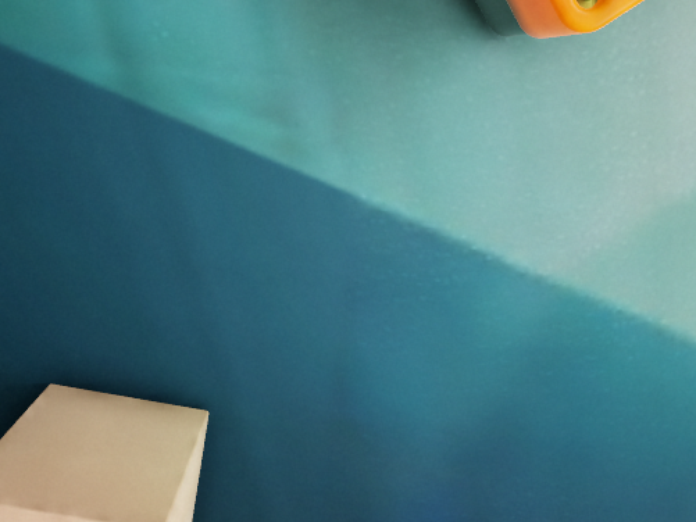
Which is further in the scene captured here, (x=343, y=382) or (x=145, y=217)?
(x=343, y=382)

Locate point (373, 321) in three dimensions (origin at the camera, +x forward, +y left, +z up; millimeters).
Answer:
(217, -9, -22)

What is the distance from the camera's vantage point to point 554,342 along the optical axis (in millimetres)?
221

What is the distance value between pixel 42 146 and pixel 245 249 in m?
0.073

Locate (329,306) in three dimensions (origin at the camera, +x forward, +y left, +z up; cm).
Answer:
(21.5, 0.6, -1.6)

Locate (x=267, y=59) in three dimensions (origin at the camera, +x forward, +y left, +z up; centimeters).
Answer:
(18.8, 2.5, 6.4)

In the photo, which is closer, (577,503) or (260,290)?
(260,290)

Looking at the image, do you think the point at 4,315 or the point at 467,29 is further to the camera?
the point at 4,315

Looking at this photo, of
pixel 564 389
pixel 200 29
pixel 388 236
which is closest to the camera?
pixel 200 29

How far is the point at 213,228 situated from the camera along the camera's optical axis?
205mm

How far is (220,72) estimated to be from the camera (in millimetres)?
189

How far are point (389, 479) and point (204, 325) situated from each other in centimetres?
9.5

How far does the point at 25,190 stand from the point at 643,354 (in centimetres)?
22.5

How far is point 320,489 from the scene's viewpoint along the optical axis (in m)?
0.240

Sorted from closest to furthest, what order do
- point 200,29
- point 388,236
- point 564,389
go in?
point 200,29, point 388,236, point 564,389

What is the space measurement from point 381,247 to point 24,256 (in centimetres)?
12.3

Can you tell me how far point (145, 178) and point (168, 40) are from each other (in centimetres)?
4.5

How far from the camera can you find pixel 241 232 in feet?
0.675

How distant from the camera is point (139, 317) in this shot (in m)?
0.215

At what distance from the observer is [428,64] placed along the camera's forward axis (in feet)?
0.619

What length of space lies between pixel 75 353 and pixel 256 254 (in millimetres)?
77

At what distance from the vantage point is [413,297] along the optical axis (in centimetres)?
21.4

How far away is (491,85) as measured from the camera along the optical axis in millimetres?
191
